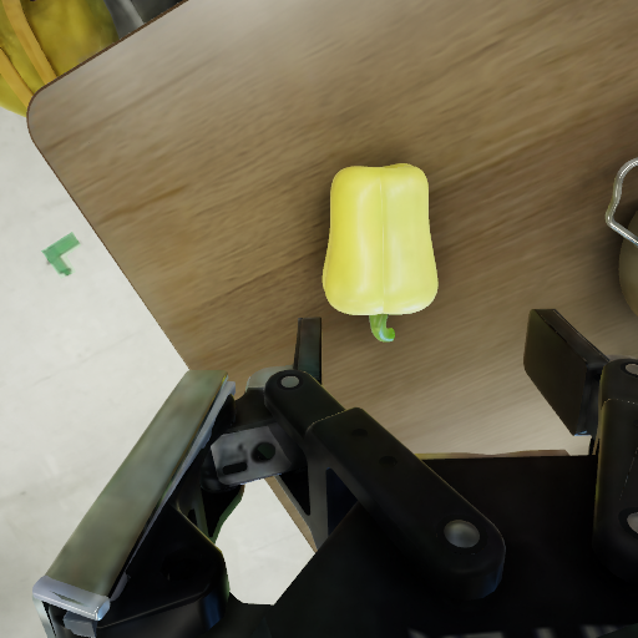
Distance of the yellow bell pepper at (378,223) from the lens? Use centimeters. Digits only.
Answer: 19.0
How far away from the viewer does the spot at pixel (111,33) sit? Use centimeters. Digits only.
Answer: 77.0
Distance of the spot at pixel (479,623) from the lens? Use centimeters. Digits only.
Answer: 6.8
